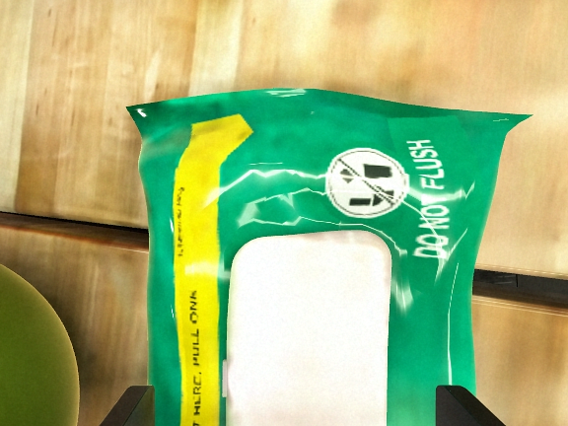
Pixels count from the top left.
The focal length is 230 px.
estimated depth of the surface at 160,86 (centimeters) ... 13.3
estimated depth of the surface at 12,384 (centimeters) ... 7.3
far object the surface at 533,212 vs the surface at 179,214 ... surface at 533,212
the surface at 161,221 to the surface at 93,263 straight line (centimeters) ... 8.8
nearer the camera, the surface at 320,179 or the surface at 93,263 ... surface at 320,179
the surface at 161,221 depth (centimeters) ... 8.7
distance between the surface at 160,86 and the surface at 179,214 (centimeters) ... 9.5
